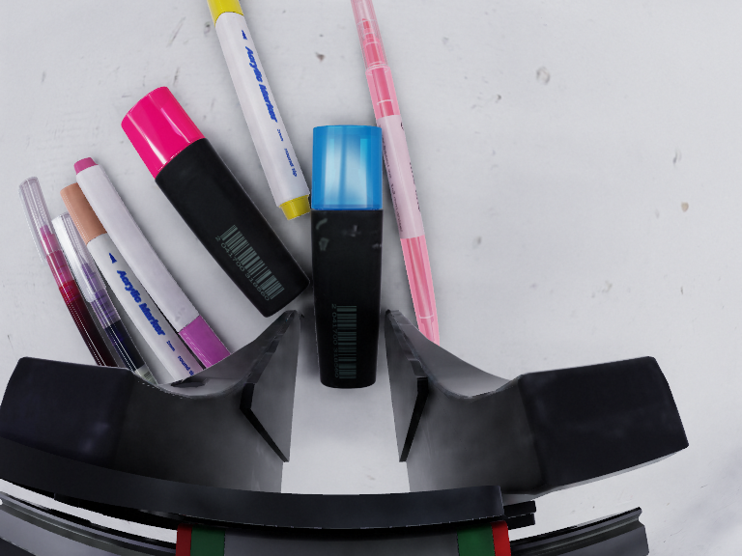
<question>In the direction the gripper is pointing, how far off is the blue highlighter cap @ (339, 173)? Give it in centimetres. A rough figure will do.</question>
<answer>3 centimetres</answer>
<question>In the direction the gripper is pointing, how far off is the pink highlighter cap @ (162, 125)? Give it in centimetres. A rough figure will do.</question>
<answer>5 centimetres</answer>
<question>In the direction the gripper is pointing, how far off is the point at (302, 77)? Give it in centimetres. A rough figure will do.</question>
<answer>7 centimetres</answer>
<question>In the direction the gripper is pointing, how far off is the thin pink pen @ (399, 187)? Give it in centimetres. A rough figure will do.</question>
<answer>3 centimetres</answer>
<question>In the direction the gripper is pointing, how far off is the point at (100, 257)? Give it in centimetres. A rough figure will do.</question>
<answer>2 centimetres</answer>
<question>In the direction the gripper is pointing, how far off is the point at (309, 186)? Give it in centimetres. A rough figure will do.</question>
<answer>4 centimetres</answer>
